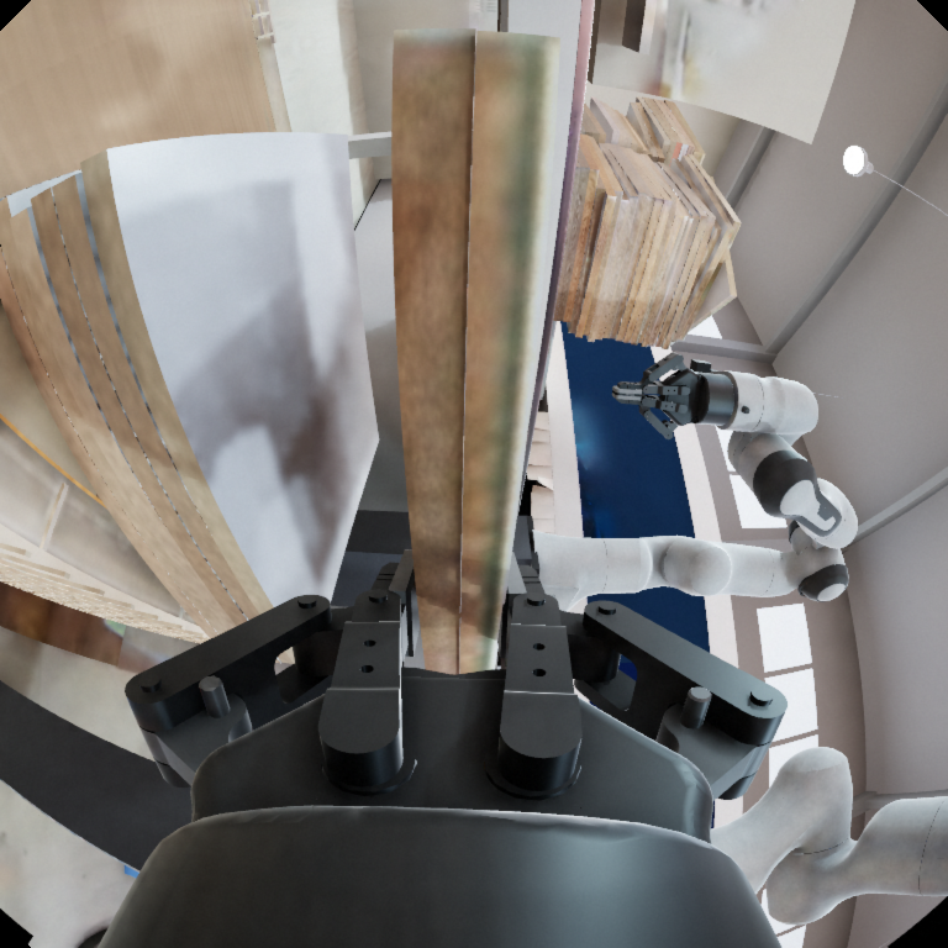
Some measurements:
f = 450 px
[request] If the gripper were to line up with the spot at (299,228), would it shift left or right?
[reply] left
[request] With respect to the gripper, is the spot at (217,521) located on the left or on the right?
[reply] left
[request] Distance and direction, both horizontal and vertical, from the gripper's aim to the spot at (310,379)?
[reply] 8.9 cm to the left; 7.4 cm up
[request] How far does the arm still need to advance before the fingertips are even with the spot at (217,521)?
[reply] 1.2 cm
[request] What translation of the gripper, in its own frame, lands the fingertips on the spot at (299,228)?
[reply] 8.8 cm to the left; 15.8 cm up; 8.3 cm forward
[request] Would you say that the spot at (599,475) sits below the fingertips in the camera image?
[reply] no
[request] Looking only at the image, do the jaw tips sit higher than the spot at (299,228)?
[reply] no
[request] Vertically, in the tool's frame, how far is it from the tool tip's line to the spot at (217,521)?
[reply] 1.7 cm up
